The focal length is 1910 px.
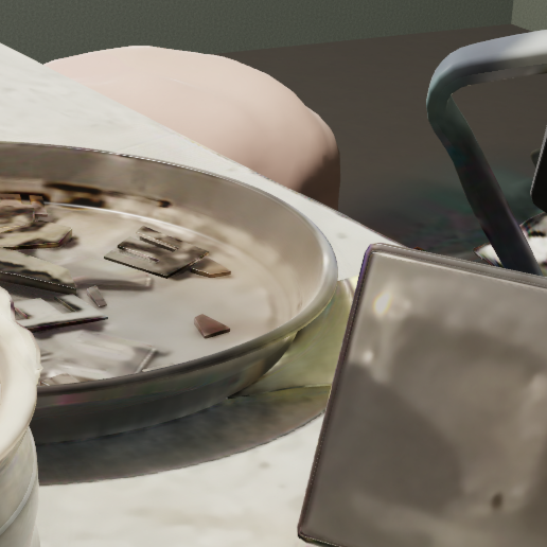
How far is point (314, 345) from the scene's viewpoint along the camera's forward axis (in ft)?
2.12

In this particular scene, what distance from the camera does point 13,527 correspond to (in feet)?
1.37

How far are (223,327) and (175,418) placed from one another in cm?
6.8

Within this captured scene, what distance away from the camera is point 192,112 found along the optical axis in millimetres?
2297

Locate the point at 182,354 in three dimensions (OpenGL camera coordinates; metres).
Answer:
(-0.030, -0.027, -0.637)

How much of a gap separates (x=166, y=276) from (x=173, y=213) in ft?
0.20

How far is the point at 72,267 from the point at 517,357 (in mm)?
251

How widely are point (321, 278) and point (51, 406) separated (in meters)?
0.13

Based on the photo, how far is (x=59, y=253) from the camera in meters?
0.72

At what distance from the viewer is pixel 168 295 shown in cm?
68.5

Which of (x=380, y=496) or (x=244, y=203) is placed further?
(x=244, y=203)

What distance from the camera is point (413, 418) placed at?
50.5cm

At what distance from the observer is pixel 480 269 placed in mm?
507

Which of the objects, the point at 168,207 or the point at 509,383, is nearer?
the point at 509,383

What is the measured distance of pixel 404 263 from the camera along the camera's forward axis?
51.1 centimetres

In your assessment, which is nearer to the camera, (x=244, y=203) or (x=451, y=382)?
(x=451, y=382)

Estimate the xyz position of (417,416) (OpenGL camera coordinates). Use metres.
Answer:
(0.038, -0.038, -0.505)
